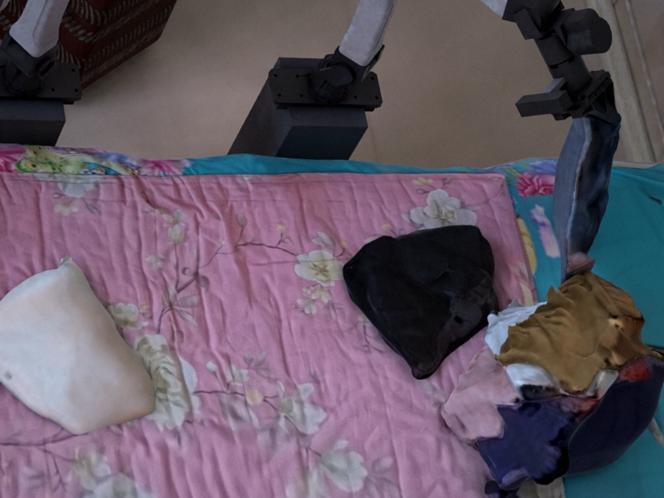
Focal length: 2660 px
The estimated depth of the cream garment near (59, 361) from the camera is 4.1 m.
Relative to the camera, the pink cloth near (480, 385) sits at a depth of 4.2 m.
The distance from the camera to the folded dark blue jeans near (577, 185) is 4.4 m.
The camera is separated from the black garment near (441, 286) by 4.4 m.
The nearer to the camera, of pixel (173, 378) and pixel (206, 132), is pixel (173, 378).
The nearer to the camera, of pixel (14, 223) and pixel (426, 66), is pixel (14, 223).
